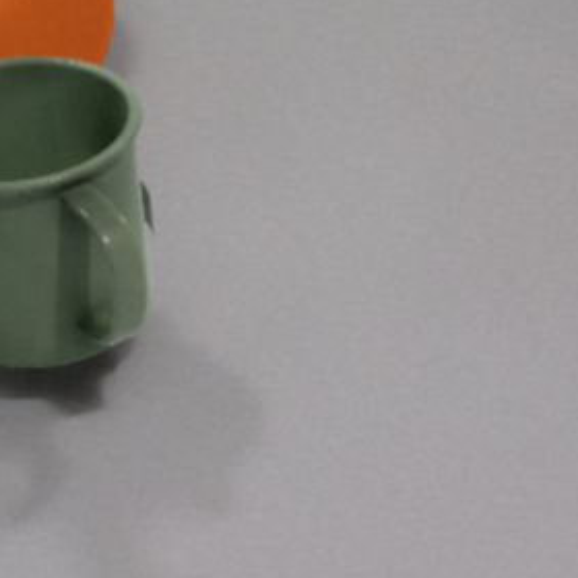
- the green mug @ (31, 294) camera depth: 6.2ft.
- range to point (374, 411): 6.3ft.
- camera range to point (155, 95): 6.9ft.
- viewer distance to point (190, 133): 6.8ft.
